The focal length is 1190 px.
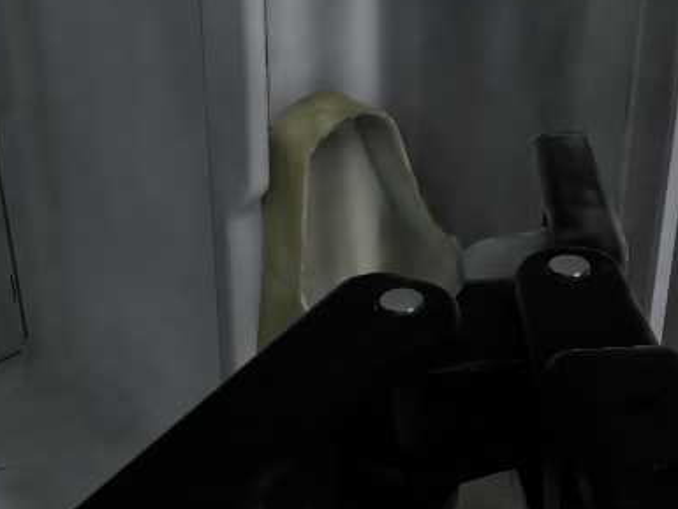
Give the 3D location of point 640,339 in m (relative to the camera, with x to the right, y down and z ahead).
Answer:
(0.029, 0.008, 0.113)

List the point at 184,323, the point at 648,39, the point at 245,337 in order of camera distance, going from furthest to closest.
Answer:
1. the point at 184,323
2. the point at 245,337
3. the point at 648,39

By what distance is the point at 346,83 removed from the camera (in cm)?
28.5

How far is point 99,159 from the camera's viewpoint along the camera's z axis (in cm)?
54.1

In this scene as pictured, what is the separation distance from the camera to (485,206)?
339 millimetres

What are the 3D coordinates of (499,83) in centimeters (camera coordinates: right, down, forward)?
(4.4, -4.7, 32.4)

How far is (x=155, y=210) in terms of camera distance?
0.52 metres

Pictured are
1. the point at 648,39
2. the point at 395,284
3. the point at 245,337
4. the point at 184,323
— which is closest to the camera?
the point at 395,284

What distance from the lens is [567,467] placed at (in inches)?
4.14

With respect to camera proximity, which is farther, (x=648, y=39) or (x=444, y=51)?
(x=444, y=51)

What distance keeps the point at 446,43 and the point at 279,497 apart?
0.715 ft

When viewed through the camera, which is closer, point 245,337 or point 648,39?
point 648,39

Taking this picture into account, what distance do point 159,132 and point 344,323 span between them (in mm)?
390

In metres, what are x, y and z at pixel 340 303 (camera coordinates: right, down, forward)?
(0.000, 0.005, 0.123)

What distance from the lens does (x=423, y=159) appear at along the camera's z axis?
31.4 centimetres

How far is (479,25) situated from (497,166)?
4.4 centimetres

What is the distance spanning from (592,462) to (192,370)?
458 millimetres

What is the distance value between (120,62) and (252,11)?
0.26 metres

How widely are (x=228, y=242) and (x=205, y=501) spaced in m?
0.19

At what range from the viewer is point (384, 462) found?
0.13m

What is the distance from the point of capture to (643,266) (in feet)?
0.67

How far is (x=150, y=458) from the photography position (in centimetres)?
10.2
